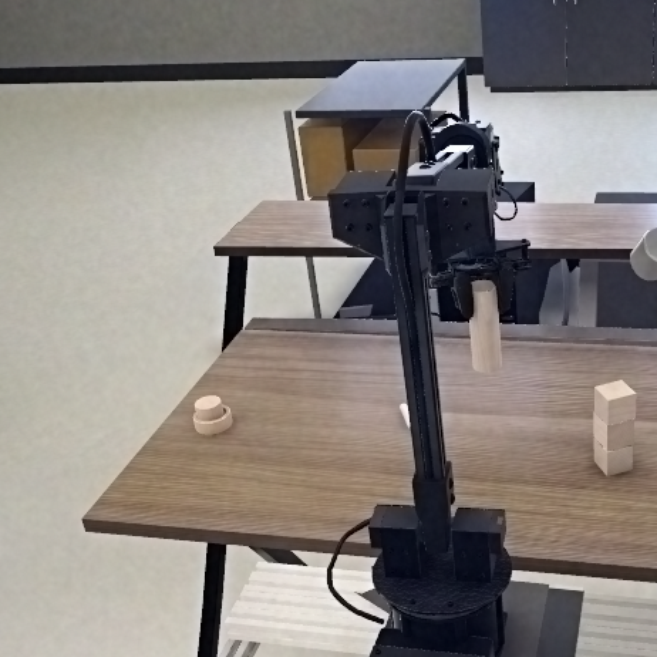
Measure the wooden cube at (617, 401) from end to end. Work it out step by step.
True size ≈ 4.2 cm
Edges: (594, 407), (635, 397)
Size in pixels = √((635 − 594)² + (407 − 397)²) = 42 px
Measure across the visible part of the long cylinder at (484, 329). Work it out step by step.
True size ≈ 9.4 cm
Edges: (481, 280), (487, 372)
Size in pixels = √((487 − 481)² + (372 − 280)²) = 92 px
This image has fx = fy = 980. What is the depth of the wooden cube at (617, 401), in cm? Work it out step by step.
Depth = focal length × true size / size in pixels = 980 × 4.2 / 42 = 98.0 cm
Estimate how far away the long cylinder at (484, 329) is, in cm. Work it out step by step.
Depth = focal length × true size / size in pixels = 980 × 9.4 / 92 = 100.1 cm
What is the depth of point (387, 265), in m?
0.628
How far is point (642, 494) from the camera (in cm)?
95.0
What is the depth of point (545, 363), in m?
1.186
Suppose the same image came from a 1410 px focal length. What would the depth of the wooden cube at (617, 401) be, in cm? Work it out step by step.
Depth = focal length × true size / size in pixels = 1410 × 4.2 / 42 = 141.0 cm
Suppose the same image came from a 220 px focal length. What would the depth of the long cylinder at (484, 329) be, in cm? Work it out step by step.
Depth = focal length × true size / size in pixels = 220 × 9.4 / 92 = 22.5 cm
